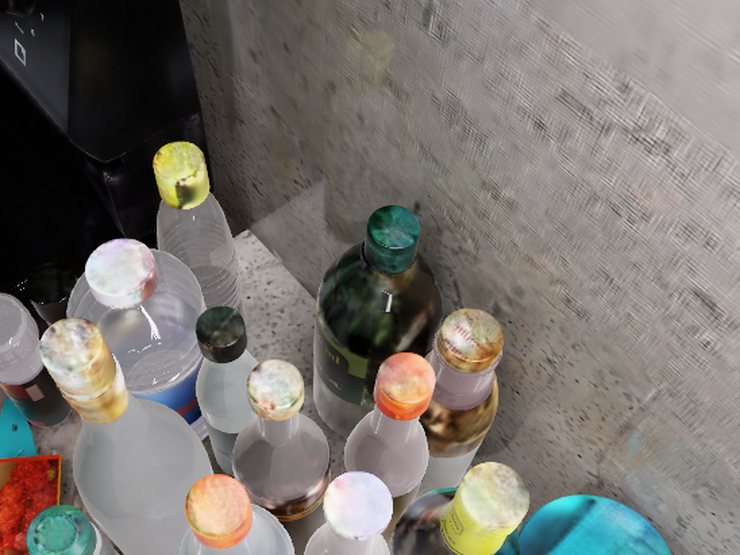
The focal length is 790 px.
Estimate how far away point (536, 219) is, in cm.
38.0
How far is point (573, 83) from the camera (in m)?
0.312
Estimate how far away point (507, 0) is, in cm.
31.5
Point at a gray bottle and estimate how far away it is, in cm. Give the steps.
Location: (118, 459)
Edge pixels: (81, 497), (197, 436)
Size in pixels = √((197 − 81)² + (497 − 436)²) = 131 px
Actual size ≈ 7.8 cm
Depth = focal length × actual size ÷ size in pixels = 790 × 7.8 ÷ 131 = 47.0 cm
